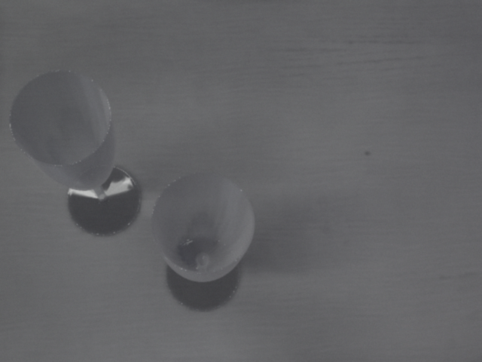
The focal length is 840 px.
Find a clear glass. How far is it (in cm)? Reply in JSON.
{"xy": [79, 143], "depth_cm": 55.1}
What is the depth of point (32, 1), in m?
0.686
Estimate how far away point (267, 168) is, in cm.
66.2
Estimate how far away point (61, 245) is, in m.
0.640
